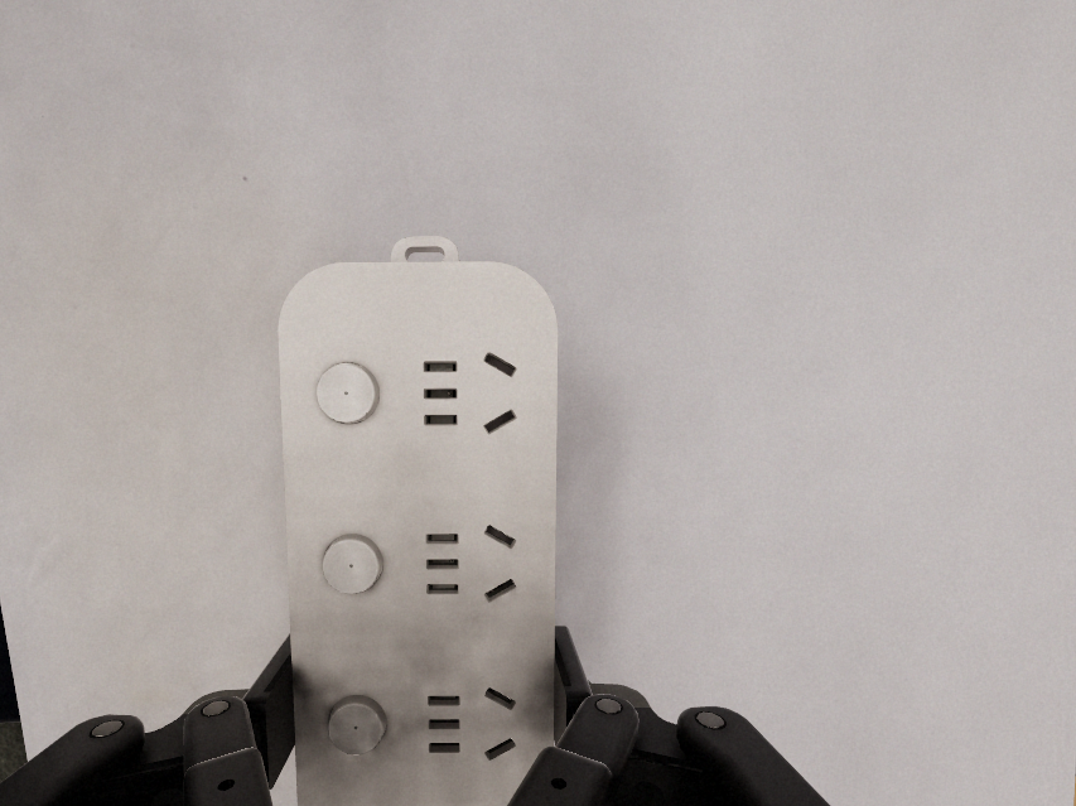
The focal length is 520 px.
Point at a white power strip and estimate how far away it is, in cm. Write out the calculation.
Location: (415, 622)
Opposite edges: (286, 527), (555, 527)
Size in pixels = 555 - 286 = 269 px
True size: about 6.6 cm
Depth = focal length * true size / size in pixels = 520 * 6.6 / 269 = 12.8 cm
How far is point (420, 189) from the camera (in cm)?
22.3
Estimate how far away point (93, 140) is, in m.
0.223
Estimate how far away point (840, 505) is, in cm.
23.4
